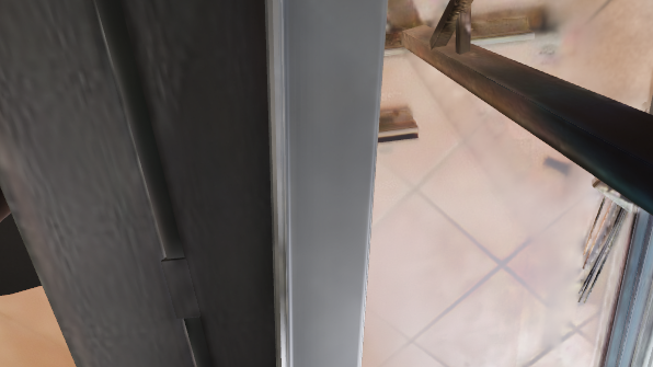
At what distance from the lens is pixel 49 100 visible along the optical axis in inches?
3.96

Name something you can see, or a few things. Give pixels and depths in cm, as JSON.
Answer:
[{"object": "grey steel bar", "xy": [327, 0], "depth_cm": 9.5}]

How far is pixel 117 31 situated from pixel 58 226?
4.6cm

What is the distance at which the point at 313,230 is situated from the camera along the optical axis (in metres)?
0.11

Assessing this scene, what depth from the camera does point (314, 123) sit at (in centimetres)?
10.4

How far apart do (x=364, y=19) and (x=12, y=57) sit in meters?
0.07

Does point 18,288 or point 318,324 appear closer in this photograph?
point 318,324

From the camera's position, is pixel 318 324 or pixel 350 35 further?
pixel 318 324

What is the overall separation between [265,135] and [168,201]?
0.03m

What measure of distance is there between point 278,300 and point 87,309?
2.20 inches

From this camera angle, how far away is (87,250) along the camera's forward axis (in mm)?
114

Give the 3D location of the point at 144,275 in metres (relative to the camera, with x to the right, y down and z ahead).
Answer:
(-0.044, 0.022, 0.118)

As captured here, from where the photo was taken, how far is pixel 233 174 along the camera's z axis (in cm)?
11.1

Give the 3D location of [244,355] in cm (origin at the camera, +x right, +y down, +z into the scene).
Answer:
(-2.2, 4.6, 13.0)

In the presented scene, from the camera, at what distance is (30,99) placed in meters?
0.10

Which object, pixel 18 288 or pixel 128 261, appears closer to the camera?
pixel 128 261

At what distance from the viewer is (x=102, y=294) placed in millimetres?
118

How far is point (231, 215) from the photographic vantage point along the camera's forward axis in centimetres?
11.4
